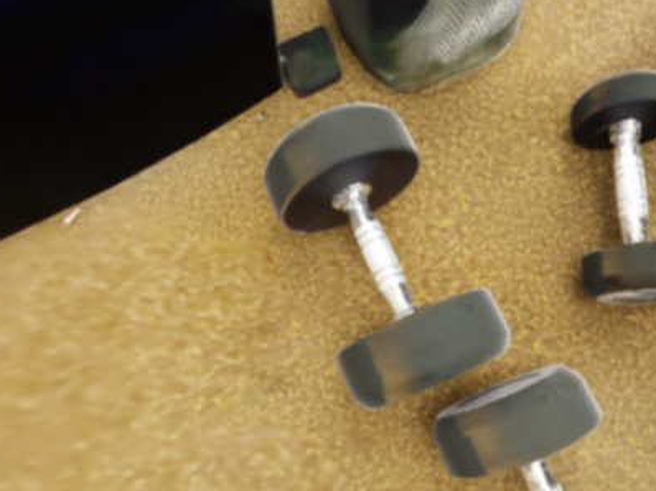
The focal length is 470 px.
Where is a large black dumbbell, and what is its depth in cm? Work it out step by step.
Pixel: (379, 157)
Opposite edges: (319, 114), (439, 383)
Span in the image = √((439 − 319)² + (383 − 114)²) = 295 px
True span ≈ 26.8 cm
Distance = focal length × true span / span in the image = 470 × 26.8 / 295 = 42.7 cm
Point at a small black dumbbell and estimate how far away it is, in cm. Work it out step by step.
Pixel: (638, 114)
Opposite edges: (617, 74), (646, 304)
Span in the image = √((646 − 617)² + (304 − 74)²) = 232 px
True span ≈ 24.9 cm
Distance = focal length × true span / span in the image = 470 × 24.9 / 232 = 50.4 cm
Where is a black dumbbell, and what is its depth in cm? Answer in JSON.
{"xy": [496, 417], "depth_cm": 39.4}
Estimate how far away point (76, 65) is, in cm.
43.6
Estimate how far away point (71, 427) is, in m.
0.559
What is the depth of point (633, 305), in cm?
54.8
